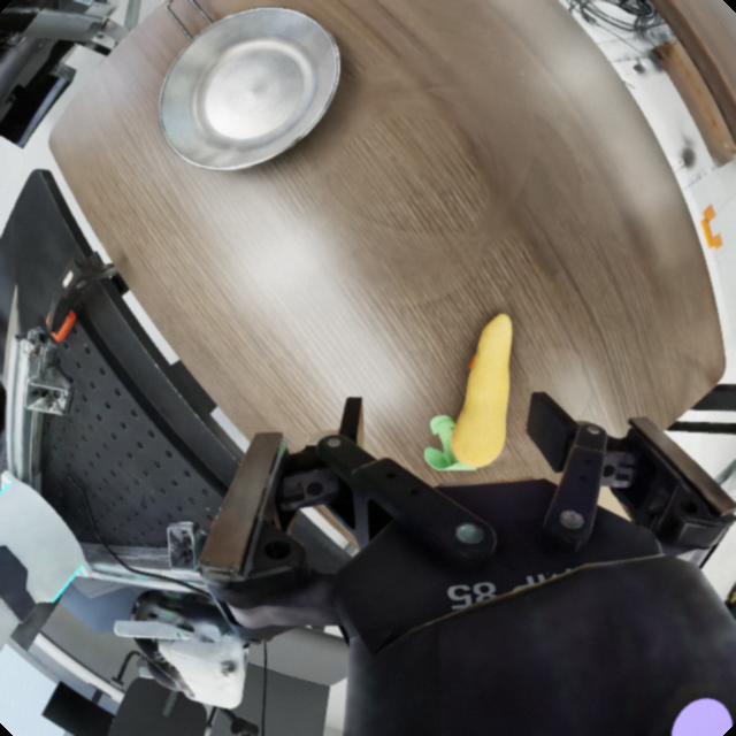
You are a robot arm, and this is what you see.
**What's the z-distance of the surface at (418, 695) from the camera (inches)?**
1.2 in

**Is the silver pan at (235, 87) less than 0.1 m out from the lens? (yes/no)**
No

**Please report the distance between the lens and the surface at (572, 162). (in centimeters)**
20.0 cm

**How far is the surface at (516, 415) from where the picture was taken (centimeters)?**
27.2 cm

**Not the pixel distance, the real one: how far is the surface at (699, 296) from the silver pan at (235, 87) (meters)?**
0.435 m

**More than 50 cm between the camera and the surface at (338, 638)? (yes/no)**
Yes

